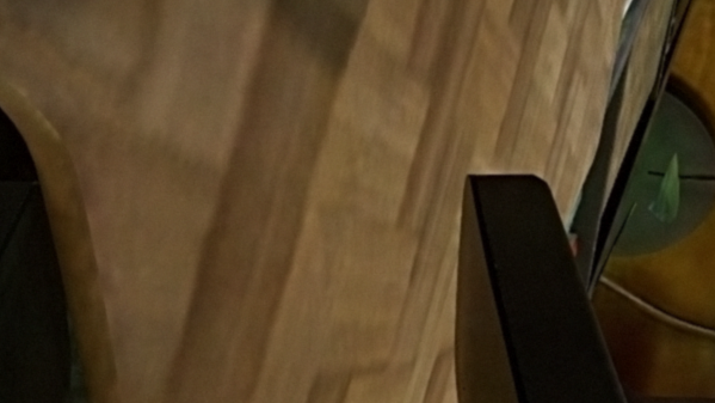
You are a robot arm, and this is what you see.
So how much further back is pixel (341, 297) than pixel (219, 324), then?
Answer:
Approximately 3.2 cm.
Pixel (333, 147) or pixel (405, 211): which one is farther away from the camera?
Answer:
The farther one is pixel (405, 211).
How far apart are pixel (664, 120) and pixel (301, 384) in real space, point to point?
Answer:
About 153.3 cm apart.
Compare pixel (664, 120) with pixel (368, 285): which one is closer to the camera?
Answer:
Closer: pixel (368, 285)
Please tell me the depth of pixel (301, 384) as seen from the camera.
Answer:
Pixel (301, 384) sits about 11.7 cm away.
